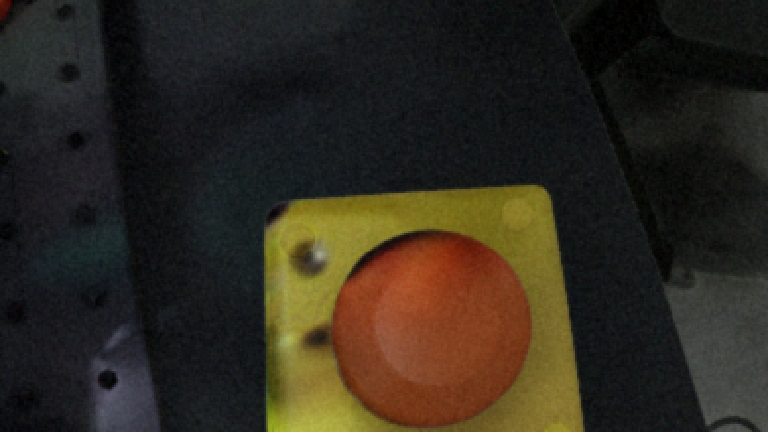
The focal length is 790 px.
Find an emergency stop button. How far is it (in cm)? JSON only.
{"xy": [453, 336], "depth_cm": 14.1}
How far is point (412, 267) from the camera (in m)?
0.145
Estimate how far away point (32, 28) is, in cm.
25.0
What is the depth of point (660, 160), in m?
1.152
